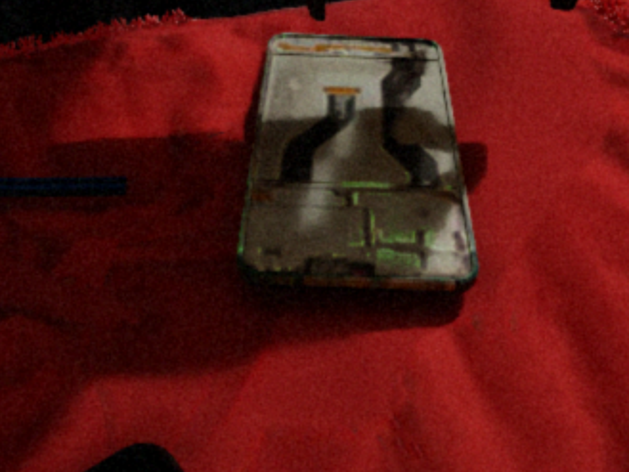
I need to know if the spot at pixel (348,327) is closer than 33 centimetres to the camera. yes
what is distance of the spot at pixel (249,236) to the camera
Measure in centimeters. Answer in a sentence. Relative to the camera, the spot at pixel (249,236) sits at a depth of 26.3 centimetres.
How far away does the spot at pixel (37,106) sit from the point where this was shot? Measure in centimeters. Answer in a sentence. From the look of it, the spot at pixel (37,106) is 32.9 centimetres from the camera.
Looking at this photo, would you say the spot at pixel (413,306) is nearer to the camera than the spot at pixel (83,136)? yes
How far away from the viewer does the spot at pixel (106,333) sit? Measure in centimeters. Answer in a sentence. The image puts the spot at pixel (106,333) at a depth of 24.9 centimetres.
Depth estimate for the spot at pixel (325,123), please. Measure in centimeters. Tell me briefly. The depth of the spot at pixel (325,123) is 31.1 centimetres.
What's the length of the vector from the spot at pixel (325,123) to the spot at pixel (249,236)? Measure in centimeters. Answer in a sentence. Measured point to point, the spot at pixel (325,123) and the spot at pixel (249,236) are 6.7 centimetres apart.
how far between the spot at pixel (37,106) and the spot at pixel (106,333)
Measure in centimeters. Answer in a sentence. The estimated distance from the spot at pixel (106,333) to the spot at pixel (37,106) is 11.9 centimetres.
